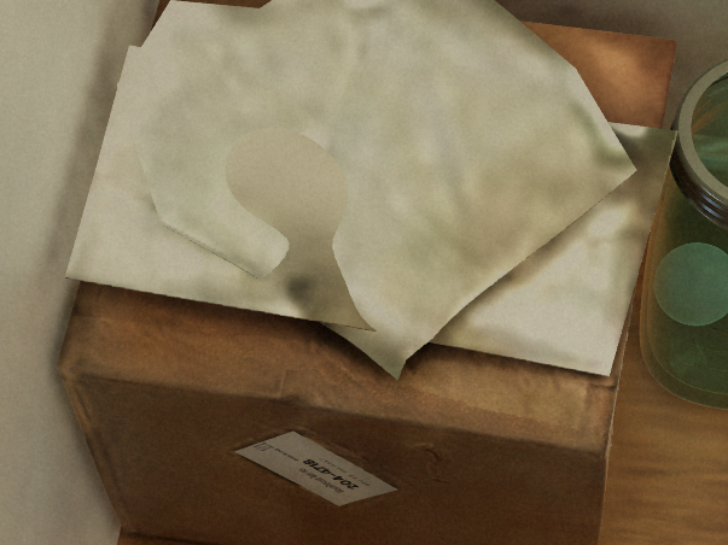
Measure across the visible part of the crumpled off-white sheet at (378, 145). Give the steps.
Actual size ≈ 18.7 cm
Edges: (166, 6), (537, 250)
Size in pixels = √((537 − 166)² + (250 − 6)²) = 444 px
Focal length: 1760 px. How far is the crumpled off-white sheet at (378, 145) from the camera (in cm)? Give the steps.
Distance from the camera = focal length × actual size / size in pixels = 1760 × 18.7 / 444 = 74.1 cm
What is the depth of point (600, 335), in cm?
67.2
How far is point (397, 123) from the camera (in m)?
0.716
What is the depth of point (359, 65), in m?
0.727
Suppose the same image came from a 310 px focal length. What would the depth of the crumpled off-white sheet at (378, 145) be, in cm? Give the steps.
Distance from the camera = focal length × actual size / size in pixels = 310 × 18.7 / 444 = 13.1 cm
